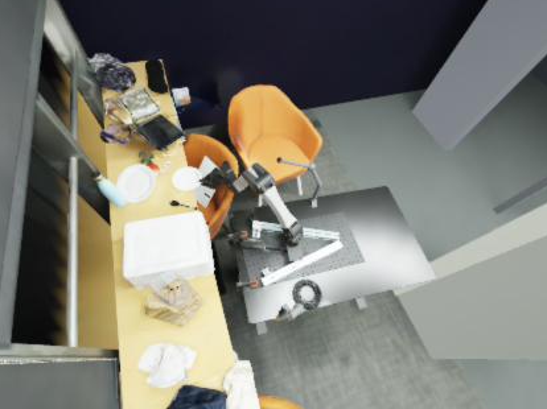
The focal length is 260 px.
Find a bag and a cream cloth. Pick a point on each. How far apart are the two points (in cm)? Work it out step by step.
Bag: pixel (176, 312), depth ≈ 107.8 cm
Cream cloth: pixel (241, 388), depth ≈ 104.2 cm
Gap across the image ≈ 40.3 cm
Depth gap = 107.8 - 104.2 = 3.6 cm
Straight-line distance = √(gap across the image² + depth gap²) = √(40.3² + 3.6²) = 40.5 cm
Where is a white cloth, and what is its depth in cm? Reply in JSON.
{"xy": [164, 366], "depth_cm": 103.7}
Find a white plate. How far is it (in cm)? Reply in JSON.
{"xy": [192, 180], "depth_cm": 154.1}
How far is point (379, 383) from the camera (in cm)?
176.5
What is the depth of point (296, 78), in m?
2.633
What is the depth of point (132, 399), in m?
1.026
